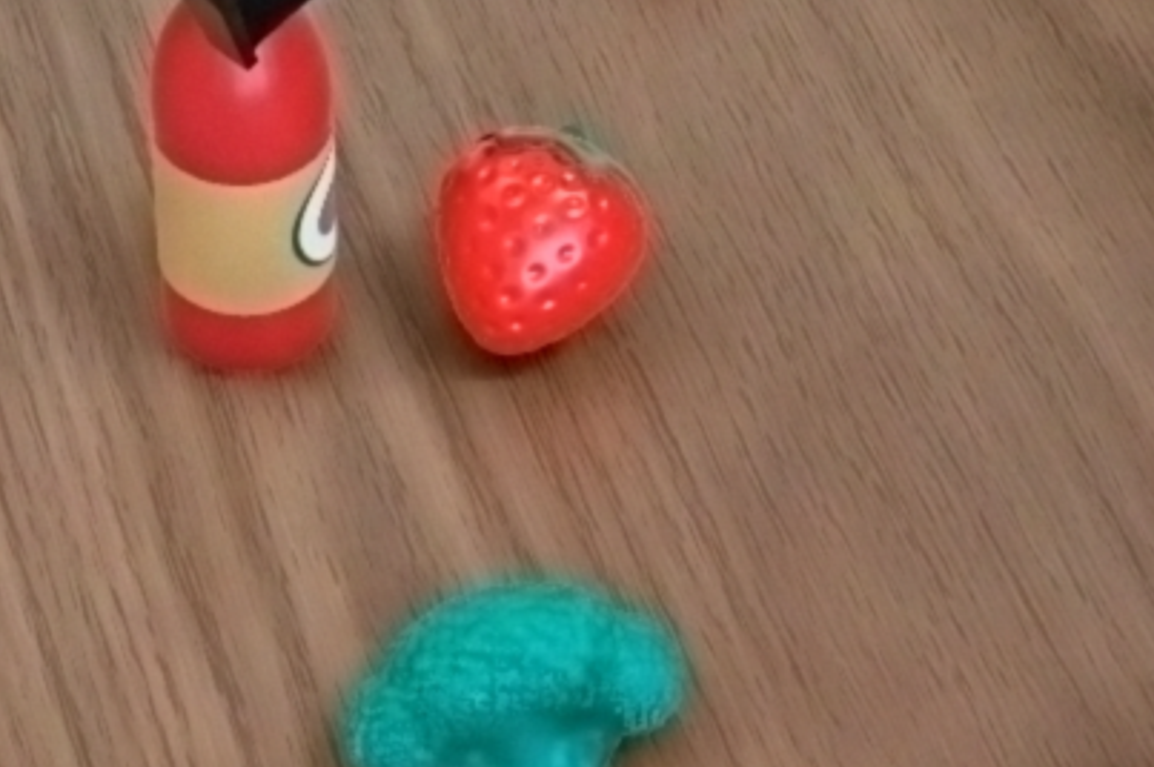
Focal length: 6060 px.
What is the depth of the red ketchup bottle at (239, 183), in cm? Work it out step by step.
Real size ≈ 3.2 cm
Edges: (155, 186), (334, 181)
Size in the image = √((334 - 155)² + (186 - 181)²) = 179 px
Depth = focal length × real size / size in the image = 6060 × 3.2 / 179 = 108.3 cm
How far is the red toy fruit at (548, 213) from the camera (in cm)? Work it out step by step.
Real size ≈ 3.8 cm
Edges: (455, 307), (606, 156)
Size in the image = √((606 - 455)² + (307 - 156)²) = 214 px
Depth = focal length × real size / size in the image = 6060 × 3.8 / 214 = 107.6 cm
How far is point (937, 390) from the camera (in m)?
1.098
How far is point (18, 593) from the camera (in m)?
1.070
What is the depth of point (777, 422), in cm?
109.4
